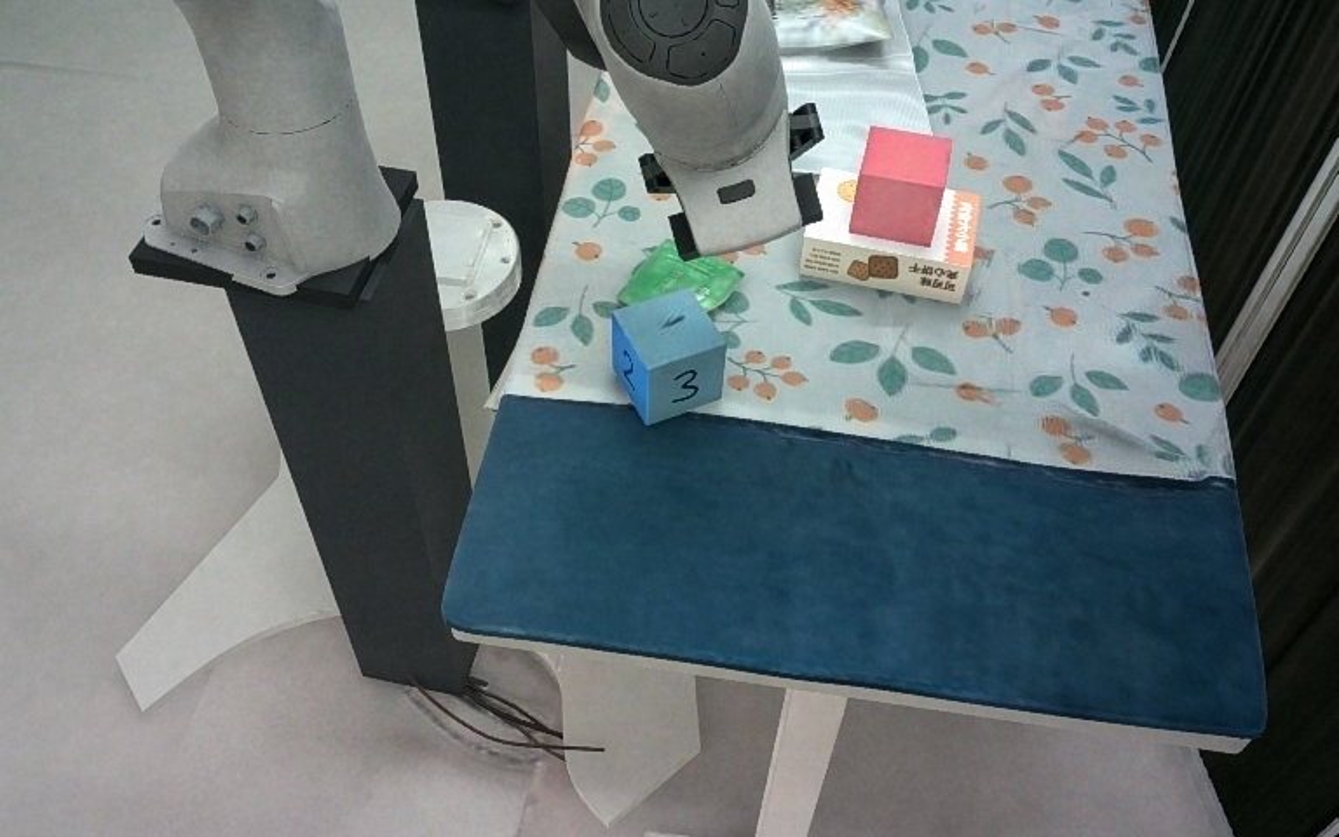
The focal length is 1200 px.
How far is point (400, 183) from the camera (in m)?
1.12
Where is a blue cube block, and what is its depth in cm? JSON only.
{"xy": [666, 337], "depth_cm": 93.4}
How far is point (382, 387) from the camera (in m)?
1.14
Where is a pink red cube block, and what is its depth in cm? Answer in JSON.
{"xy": [902, 192], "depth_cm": 100.5}
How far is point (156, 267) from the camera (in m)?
1.05
